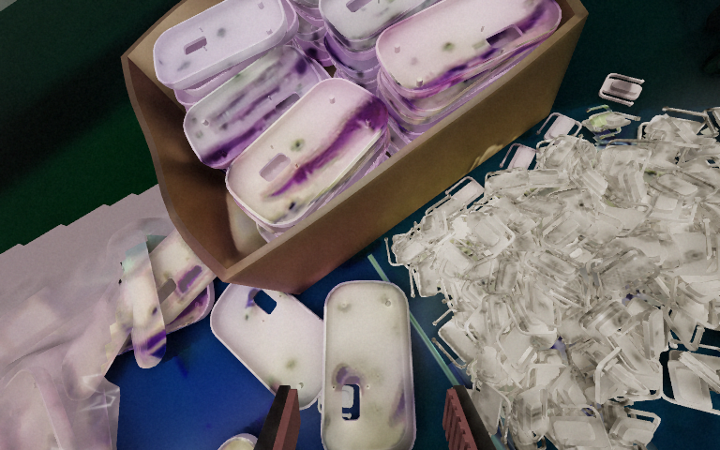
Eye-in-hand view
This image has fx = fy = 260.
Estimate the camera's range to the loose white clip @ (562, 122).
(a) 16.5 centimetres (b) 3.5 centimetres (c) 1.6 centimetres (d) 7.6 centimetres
(a)
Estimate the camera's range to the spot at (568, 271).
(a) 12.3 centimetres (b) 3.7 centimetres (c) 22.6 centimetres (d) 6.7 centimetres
(a)
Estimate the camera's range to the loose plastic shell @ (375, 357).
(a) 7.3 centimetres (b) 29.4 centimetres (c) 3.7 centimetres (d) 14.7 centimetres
(d)
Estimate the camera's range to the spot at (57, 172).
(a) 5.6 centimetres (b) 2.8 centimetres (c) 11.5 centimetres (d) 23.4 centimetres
(d)
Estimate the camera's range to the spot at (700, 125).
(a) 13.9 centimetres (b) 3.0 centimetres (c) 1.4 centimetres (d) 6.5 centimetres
(a)
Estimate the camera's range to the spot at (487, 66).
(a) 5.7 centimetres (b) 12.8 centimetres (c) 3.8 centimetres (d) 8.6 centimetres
(b)
